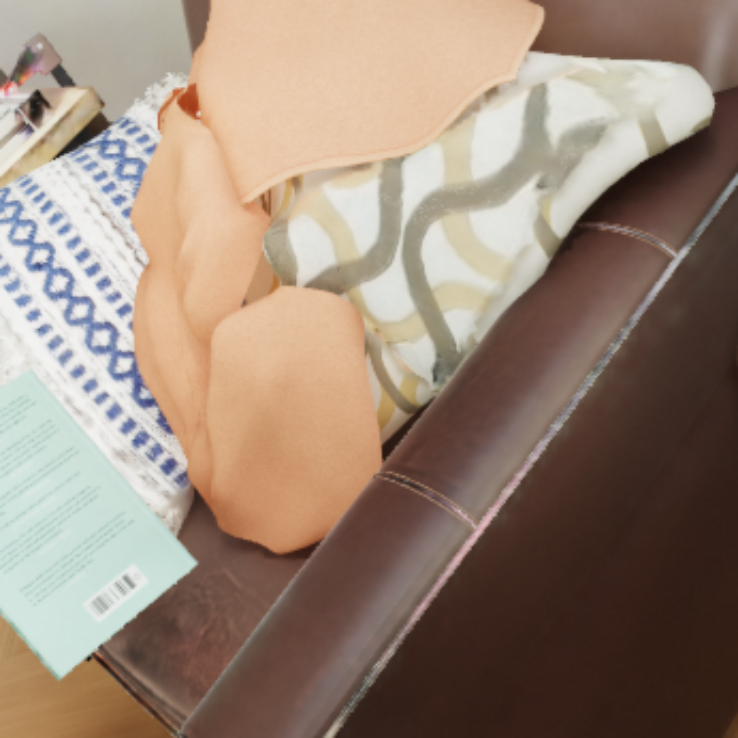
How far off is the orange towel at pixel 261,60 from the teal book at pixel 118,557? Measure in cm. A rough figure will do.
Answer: 45
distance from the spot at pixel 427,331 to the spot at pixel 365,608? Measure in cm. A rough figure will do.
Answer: 27
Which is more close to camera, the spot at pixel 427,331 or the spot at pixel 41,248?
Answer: spot at pixel 427,331
